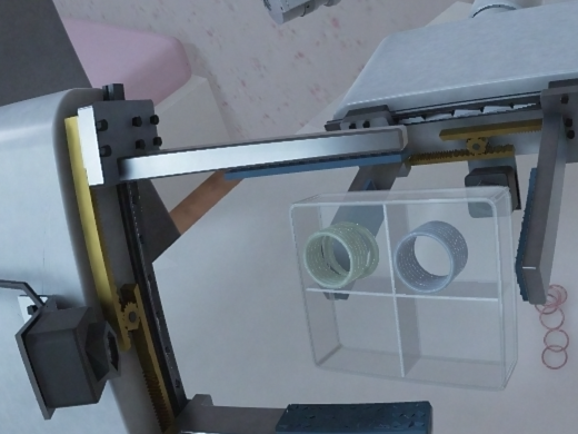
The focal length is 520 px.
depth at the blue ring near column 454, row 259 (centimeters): 14.8
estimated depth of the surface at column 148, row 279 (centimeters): 19.2
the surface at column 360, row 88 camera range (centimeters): 27.5
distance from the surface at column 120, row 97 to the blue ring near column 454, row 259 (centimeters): 12.9
